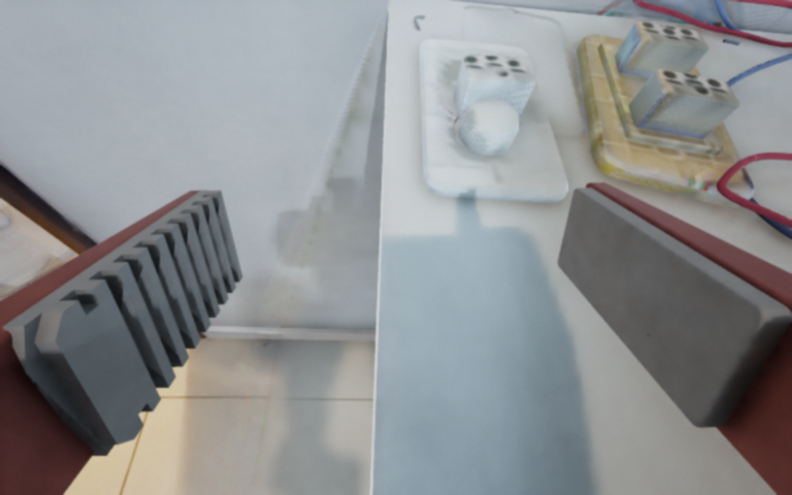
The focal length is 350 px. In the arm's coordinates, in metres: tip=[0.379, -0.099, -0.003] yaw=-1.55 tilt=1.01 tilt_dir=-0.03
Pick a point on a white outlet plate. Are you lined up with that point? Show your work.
White outlet plate: at (503, 125)
Going straight down, the gripper lands at: (384, 315)
Offset right in the image ≈ 0.049 m
Offset up in the image ≈ 0.076 m
Image right, in the arm's axes = (cos(yaw), sin(yaw)) = (cos(-1.55), sin(-1.55)) = (0.021, -1.000)
Image up, in the arm's axes = (-sin(yaw), cos(yaw)) = (1.000, 0.021)
Move = offset right * image right + offset up * image up = 0.049 * (0.021, -1.000) + 0.076 * (1.000, 0.021) = (0.077, -0.047) m
Goal = tip + move = (0.379, -0.099) + (0.077, -0.047) = (0.456, -0.146) m
Distance to move = sqrt(0.077^2 + (-0.047)^2) = 0.090 m
Lined up (within 0.02 m)? 0.090 >= 0.02, so no
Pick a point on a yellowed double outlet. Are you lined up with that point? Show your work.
Yellowed double outlet: at (638, 99)
Going straight down, the gripper lands at: (384, 315)
Offset right in the image ≈ 0.119 m
Offset up in the image ≈ 0.101 m
Image right, in the arm's axes = (cos(yaw), sin(yaw)) = (cos(-1.55), sin(-1.55)) = (0.021, -1.000)
Image up, in the arm's axes = (-sin(yaw), cos(yaw)) = (1.000, 0.021)
Move = offset right * image right + offset up * image up = 0.119 * (0.021, -1.000) + 0.101 * (1.000, 0.021) = (0.103, -0.117) m
Goal = tip + move = (0.379, -0.099) + (0.103, -0.117) = (0.482, -0.216) m
Distance to move = sqrt(0.103^2 + (-0.117)^2) = 0.156 m
Lined up (within 0.02 m)? 0.156 >= 0.02, so no
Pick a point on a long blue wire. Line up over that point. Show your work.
Long blue wire: at (757, 67)
Going straight down, the gripper lands at: (384, 315)
Offset right in the image ≈ 0.207 m
Offset up in the image ≈ 0.140 m
Image right, in the arm's axes = (cos(yaw), sin(yaw)) = (cos(-1.55), sin(-1.55)) = (0.021, -1.000)
Image up, in the arm's axes = (-sin(yaw), cos(yaw)) = (1.000, 0.021)
Move = offset right * image right + offset up * image up = 0.207 * (0.021, -1.000) + 0.140 * (1.000, 0.021) = (0.144, -0.204) m
Goal = tip + move = (0.379, -0.099) + (0.144, -0.204) = (0.523, -0.303) m
Distance to move = sqrt(0.144^2 + (-0.204)^2) = 0.250 m
Lined up already (within 0.02 m)? 0.250 >= 0.02, so no
